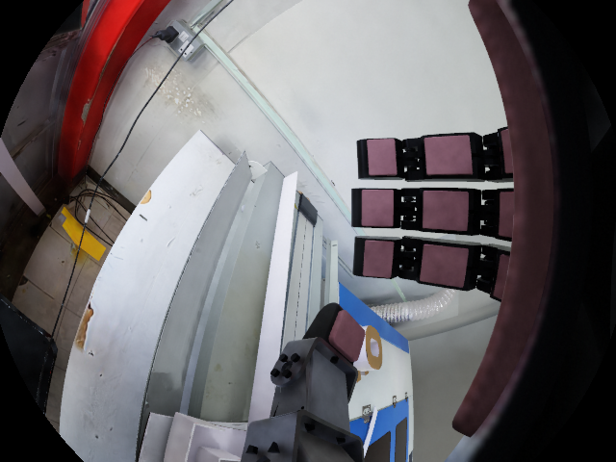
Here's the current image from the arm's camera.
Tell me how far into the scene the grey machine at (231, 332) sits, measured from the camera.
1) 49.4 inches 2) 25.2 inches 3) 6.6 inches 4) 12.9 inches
4)
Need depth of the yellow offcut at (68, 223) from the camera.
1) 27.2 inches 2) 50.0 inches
1)
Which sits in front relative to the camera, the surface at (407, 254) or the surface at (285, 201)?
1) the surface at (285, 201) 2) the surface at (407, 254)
2)
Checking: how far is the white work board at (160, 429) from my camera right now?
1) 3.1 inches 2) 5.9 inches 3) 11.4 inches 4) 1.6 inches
2)
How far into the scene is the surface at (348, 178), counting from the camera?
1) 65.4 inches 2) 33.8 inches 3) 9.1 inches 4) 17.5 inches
2)
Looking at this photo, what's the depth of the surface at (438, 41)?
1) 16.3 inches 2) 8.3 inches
1)
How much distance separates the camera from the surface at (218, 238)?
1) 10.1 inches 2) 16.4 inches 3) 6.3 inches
2)
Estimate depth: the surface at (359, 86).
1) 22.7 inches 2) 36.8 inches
1)
